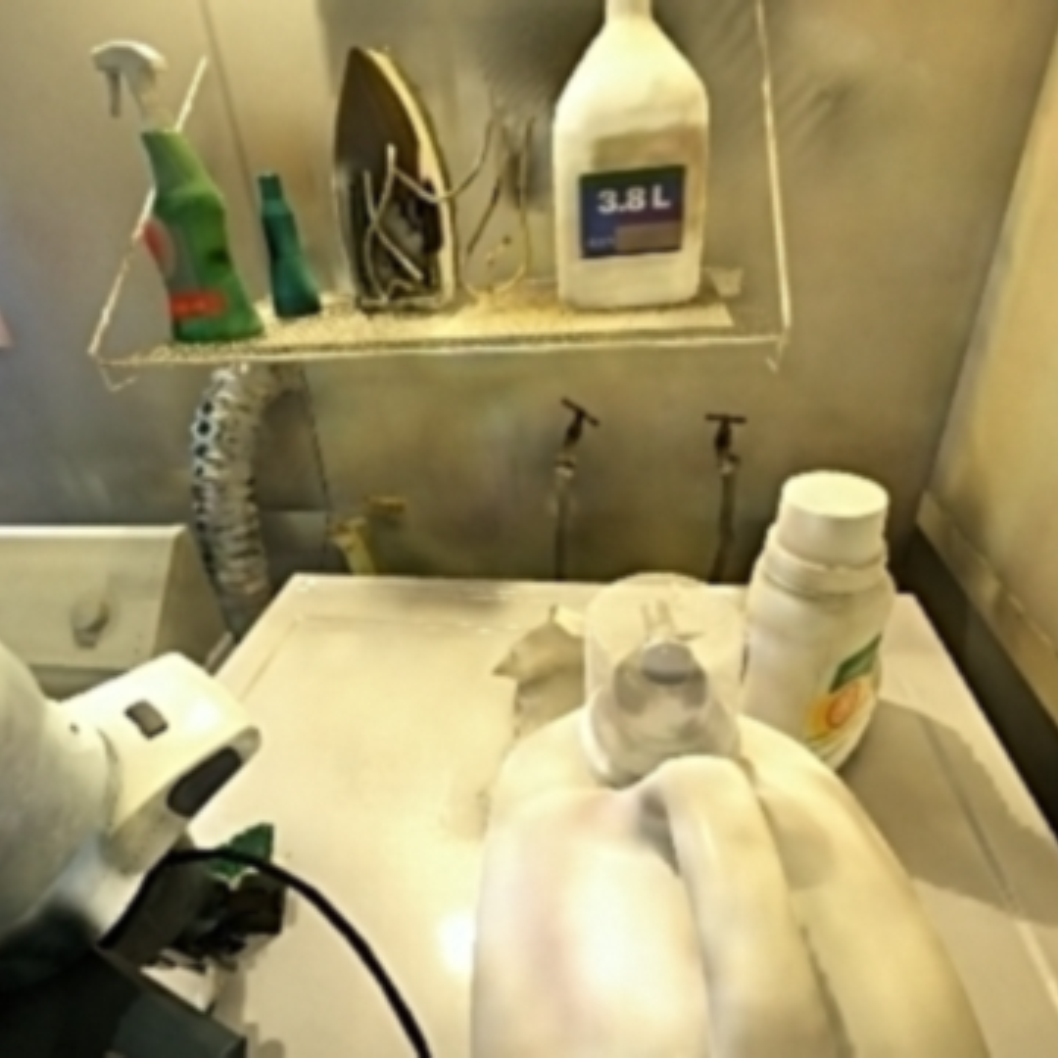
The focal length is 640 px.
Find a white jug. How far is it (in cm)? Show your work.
Pixel: (603, 130)
Edges: (553, 154), (707, 154)
Apparent size = 707 - 553 = 154 px
True size ≈ 13.8 cm
Depth = focal length * true size / apparent size = 640 * 13.8 / 154 = 57.4 cm
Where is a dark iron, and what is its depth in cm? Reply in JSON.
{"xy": [395, 139], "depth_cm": 64.6}
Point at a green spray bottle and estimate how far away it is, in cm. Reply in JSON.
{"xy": [195, 248], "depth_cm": 64.5}
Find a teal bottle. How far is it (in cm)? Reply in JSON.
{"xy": [283, 236], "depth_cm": 72.6}
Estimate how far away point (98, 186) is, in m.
0.90
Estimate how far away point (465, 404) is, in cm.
95.3
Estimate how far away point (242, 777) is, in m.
0.53
